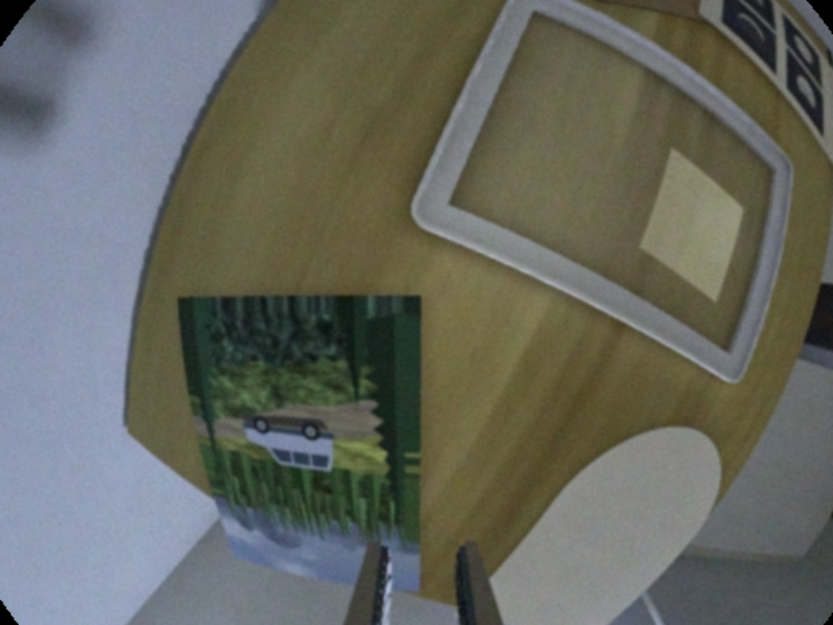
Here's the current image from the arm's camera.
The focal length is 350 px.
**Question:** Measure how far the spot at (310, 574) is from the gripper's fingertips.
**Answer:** 16.6 cm.

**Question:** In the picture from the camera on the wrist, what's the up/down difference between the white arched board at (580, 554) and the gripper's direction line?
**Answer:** Down 8.5 cm.

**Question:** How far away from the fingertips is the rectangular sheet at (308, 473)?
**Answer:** 10.8 cm.

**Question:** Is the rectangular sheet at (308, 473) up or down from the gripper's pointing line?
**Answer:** Down.

